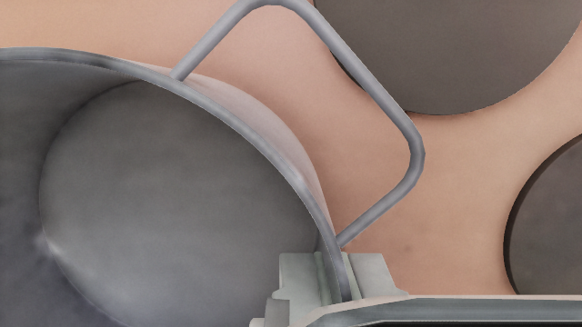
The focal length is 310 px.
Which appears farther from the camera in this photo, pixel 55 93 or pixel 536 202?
pixel 536 202

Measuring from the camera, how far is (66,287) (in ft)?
0.417

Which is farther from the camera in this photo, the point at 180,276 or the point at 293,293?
the point at 180,276

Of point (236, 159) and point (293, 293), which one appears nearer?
point (293, 293)

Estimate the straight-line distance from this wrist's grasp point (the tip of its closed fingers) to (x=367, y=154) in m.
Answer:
0.055

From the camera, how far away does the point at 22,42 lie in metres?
0.115

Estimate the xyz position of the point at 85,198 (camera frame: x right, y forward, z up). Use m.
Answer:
(-0.079, 0.121, -0.013)

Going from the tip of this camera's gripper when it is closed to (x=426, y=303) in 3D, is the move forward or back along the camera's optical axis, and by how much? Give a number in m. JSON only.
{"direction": "back", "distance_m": 0.068}

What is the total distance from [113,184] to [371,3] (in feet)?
0.379

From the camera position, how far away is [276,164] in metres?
0.057

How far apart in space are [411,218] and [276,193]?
59 mm

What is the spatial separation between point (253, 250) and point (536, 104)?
12.5cm

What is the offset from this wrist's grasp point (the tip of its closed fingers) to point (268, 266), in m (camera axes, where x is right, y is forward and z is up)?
(-0.020, 0.036, -0.009)

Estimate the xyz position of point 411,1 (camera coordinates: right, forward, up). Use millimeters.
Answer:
(42, 110, 57)

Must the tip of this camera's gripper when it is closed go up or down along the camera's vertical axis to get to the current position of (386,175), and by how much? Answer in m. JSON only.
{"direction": "up", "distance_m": 0.028}

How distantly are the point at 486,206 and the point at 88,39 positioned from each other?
0.170 meters

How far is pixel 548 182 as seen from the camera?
125 millimetres

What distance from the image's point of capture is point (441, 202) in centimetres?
13.1

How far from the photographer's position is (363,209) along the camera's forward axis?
0.431ft

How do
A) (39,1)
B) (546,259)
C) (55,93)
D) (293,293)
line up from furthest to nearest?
1. (546,259)
2. (39,1)
3. (55,93)
4. (293,293)

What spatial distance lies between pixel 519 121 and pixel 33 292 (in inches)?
7.70

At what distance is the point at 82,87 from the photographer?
3.79 inches

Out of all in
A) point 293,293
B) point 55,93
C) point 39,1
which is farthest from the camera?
point 39,1

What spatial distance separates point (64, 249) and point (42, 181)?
0.029 meters

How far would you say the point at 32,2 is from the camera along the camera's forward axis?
0.367 feet

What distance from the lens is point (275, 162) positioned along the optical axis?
0.186ft

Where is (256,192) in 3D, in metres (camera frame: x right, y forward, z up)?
(-0.013, 0.119, -0.011)
